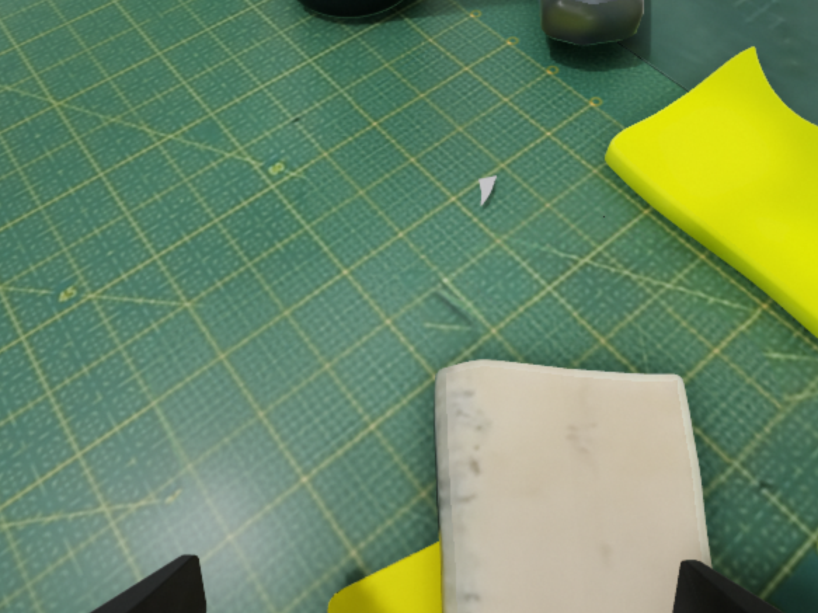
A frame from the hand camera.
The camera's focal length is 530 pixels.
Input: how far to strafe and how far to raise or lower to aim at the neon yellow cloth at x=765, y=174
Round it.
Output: 5 in right, 3 in up
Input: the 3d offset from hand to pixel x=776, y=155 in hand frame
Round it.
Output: 5 in right, 3 in up, 5 in forward
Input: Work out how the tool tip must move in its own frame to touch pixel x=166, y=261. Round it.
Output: 4 in left, 1 in up, 4 in forward
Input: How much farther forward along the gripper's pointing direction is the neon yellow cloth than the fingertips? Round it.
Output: ~5 in
